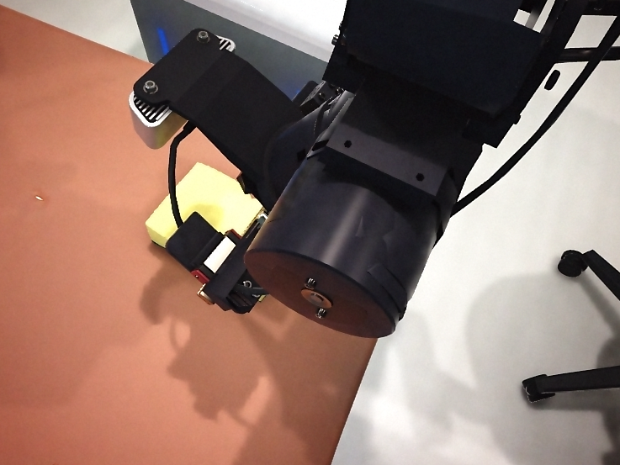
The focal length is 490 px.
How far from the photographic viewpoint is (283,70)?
0.743 metres

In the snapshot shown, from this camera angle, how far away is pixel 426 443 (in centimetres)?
101.5

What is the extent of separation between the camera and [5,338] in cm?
34.6

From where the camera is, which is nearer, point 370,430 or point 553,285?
point 370,430

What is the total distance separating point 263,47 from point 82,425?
569mm

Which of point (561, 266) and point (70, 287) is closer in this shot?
point (70, 287)

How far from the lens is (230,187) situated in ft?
1.292

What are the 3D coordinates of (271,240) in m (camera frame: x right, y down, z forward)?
(-0.013, 0.003, 0.162)

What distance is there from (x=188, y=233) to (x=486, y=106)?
0.174 m

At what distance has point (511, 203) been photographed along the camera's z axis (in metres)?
1.337

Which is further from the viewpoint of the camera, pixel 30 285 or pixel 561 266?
pixel 561 266

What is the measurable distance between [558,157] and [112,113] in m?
1.345

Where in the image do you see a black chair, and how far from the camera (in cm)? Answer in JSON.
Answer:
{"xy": [581, 379], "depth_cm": 100.4}

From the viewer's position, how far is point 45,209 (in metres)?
0.396

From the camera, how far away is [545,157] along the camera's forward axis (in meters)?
1.432

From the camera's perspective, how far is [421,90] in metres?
0.174

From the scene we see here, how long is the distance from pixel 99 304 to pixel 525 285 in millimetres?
1104

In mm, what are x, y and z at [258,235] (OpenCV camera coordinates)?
(-18, 1, 174)
